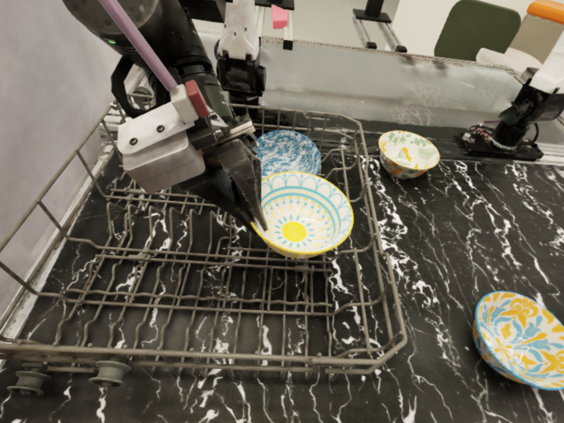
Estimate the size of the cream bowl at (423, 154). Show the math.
Actual size ≈ 11.9 cm
Edge pixels: (380, 156), (437, 150)
Size in the image = √((437 − 380)² + (156 − 150)²) = 57 px
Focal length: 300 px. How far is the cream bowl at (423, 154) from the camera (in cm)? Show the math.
Distance = focal length × actual size / size in the image = 300 × 11.9 / 57 = 62.6 cm
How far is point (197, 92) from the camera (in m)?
0.162
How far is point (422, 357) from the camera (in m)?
0.392
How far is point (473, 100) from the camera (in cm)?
88.7
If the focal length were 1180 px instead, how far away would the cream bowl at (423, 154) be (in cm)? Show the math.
Distance = focal length × actual size / size in the image = 1180 × 11.9 / 57 = 246.4 cm
